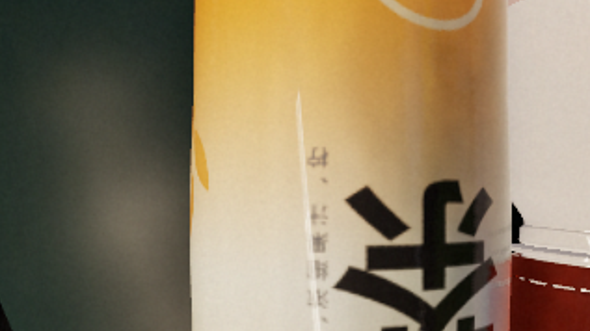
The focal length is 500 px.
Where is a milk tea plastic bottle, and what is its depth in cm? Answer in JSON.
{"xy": [343, 278], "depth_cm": 5.8}
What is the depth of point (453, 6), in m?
0.063
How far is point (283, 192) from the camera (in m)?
0.060
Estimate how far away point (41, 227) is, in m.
0.115
